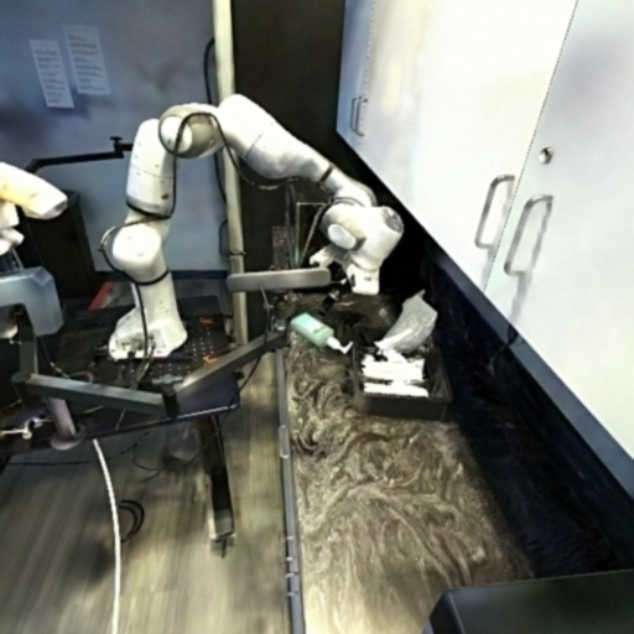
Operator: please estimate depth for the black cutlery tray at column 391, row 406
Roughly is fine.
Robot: It's about 1.00 meters away.
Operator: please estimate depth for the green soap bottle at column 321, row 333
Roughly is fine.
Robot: It's about 1.23 meters away.
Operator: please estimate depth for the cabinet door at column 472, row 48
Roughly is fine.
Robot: It's about 0.64 meters away.
